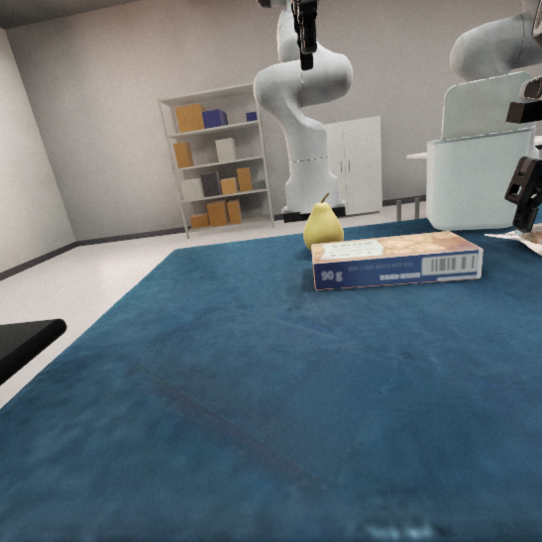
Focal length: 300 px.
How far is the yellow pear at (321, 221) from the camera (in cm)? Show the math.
Actual size: about 5.5 cm
Edges: (305, 227), (336, 217)
Size in pixels = sqrt((336 - 305)^2 + (227 - 217)^2) = 33 px
Distance = focal length * actual size / size in pixels = 300 * 5.5 / 33 = 50.0 cm
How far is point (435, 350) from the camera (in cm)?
25.7
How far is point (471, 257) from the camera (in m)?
0.359
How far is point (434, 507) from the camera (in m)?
0.149
